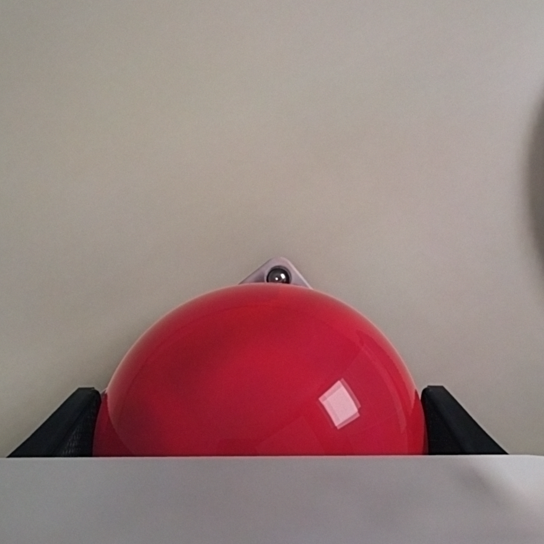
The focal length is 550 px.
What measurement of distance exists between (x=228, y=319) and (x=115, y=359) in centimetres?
10.8

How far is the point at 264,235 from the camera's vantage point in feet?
0.755

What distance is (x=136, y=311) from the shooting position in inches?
8.91

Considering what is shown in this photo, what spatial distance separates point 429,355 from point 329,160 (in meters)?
0.092

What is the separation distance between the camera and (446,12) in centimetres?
24.2

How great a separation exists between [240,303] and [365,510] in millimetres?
111

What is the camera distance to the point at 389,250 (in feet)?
0.753

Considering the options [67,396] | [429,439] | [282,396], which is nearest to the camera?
[282,396]

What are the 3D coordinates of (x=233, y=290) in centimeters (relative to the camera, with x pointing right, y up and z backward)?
(-1.0, -0.5, -14.7)

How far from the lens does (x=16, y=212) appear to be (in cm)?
23.1

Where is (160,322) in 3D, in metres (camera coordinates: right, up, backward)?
(-0.030, -0.013, -0.146)

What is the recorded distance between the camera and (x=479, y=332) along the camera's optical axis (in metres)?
0.226

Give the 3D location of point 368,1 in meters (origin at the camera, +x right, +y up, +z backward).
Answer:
(0.043, 0.121, -0.242)

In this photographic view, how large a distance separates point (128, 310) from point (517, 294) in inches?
6.36

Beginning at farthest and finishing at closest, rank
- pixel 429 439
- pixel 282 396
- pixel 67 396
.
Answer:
pixel 67 396 > pixel 429 439 > pixel 282 396

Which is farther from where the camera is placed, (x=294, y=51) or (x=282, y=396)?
(x=294, y=51)

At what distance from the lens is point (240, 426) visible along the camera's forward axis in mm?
118

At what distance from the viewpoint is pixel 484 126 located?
23.6 centimetres

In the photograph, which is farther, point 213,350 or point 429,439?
point 429,439

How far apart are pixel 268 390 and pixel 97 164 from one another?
0.502 ft

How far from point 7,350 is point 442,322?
0.179 meters

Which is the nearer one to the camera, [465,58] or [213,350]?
[213,350]

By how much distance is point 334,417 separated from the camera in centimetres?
12.1
